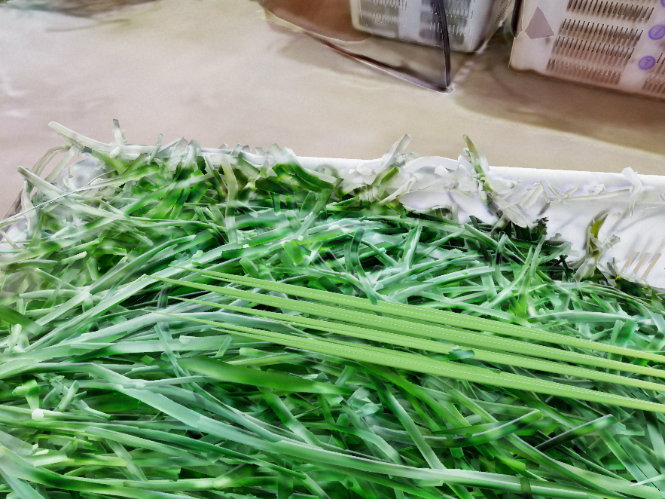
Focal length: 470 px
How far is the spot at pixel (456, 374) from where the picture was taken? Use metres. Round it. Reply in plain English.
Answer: About 0.26 m from the camera.
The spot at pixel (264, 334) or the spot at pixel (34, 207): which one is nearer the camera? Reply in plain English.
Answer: The spot at pixel (264, 334), I think.
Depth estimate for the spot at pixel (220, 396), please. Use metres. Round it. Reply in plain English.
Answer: 0.26 m, roughly.
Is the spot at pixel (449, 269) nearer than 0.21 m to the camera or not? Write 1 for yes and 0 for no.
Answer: 0
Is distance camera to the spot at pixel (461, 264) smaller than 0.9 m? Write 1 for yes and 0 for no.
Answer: 1
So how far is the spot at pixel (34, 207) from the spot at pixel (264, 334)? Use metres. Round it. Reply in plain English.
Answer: I get 0.21 m.
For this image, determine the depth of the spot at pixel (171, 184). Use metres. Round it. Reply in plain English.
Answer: Roughly 0.40 m.
